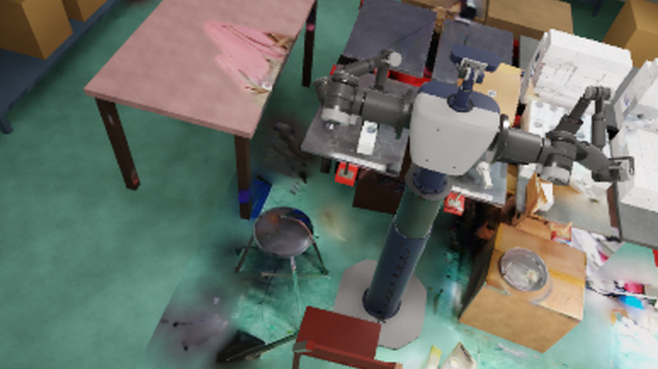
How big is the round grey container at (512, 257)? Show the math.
True size ≈ 22.3 cm
Edge pixels: (501, 270), (547, 270)
Size in the image = 547 − 501 = 46 px
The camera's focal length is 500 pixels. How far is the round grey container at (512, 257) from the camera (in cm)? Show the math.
Depth = focal length × true size / size in the image = 500 × 22.3 / 46 = 242.4 cm
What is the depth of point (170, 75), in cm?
244.4
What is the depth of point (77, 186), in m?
2.839
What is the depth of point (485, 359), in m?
2.667
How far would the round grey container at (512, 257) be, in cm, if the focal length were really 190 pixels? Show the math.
Depth = focal length × true size / size in the image = 190 × 22.3 / 46 = 92.1 cm
